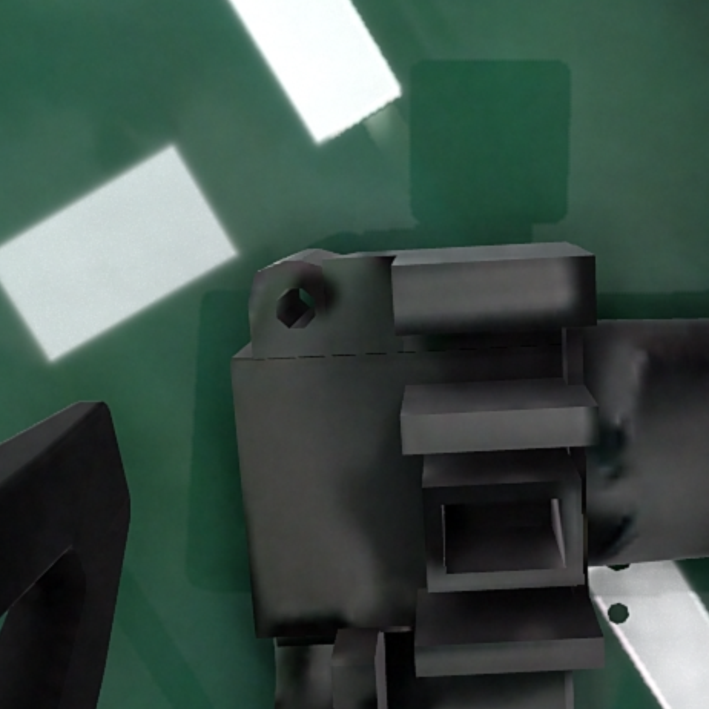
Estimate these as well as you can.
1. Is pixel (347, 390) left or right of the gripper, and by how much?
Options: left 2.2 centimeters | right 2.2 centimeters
left 2.2 centimeters
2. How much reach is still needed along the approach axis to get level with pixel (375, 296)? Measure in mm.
10 millimeters.
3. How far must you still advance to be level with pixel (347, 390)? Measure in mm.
6 millimeters.
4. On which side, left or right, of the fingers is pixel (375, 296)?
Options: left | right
left
